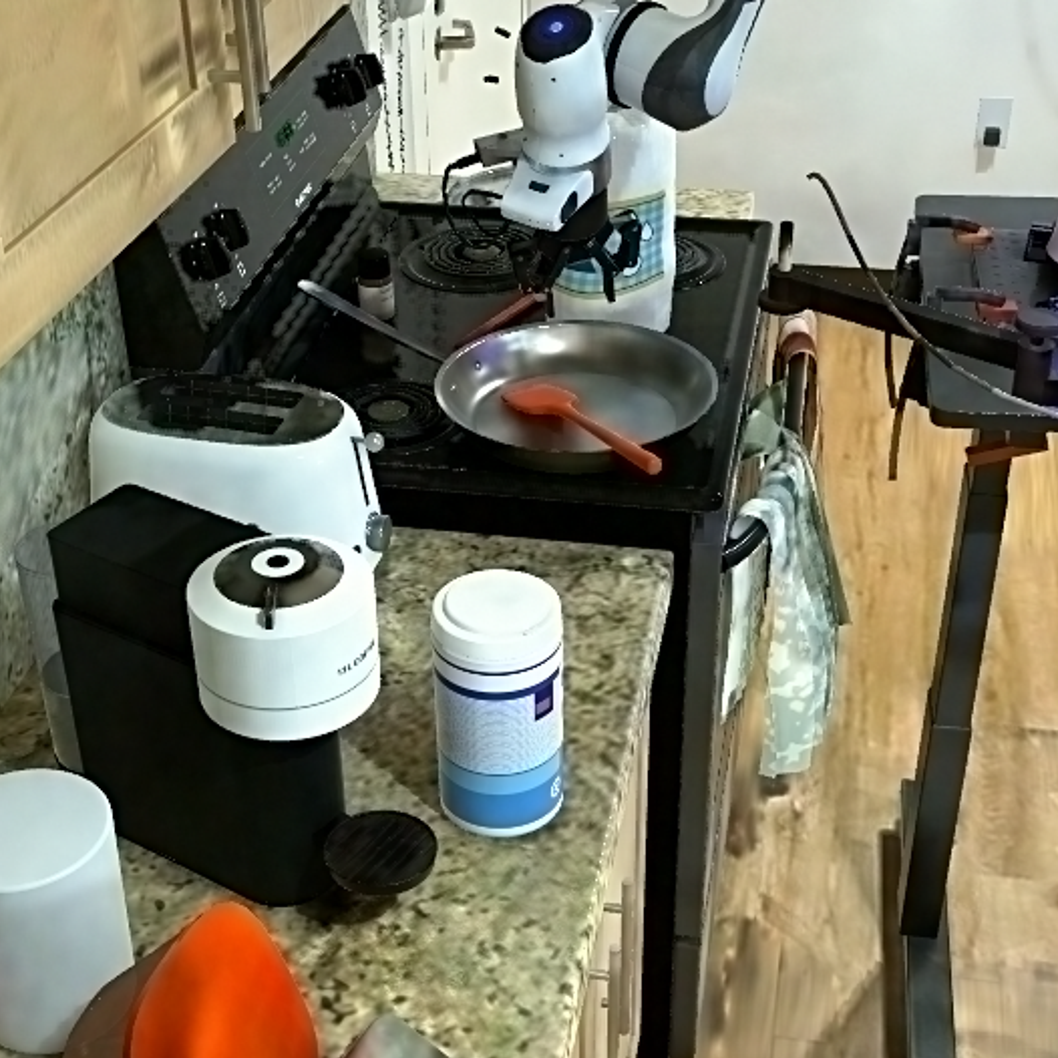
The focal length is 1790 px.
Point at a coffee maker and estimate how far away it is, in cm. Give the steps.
Pixel: (250, 805)
Edges: (236, 521), (250, 900)
Size in pixels = √((250 - 236)² + (900 - 521)²) = 379 px
Physical size ≈ 31.5 cm
Distance = focal length · physical size / size in pixels = 1790 · 31.5 / 379 = 148.8 cm
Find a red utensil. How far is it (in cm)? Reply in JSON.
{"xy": [542, 401], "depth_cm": 198.8}
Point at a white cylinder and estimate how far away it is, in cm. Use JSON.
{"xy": [57, 934], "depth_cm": 128.2}
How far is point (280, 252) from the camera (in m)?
2.129
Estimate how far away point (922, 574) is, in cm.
336.7
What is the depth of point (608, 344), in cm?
210.3
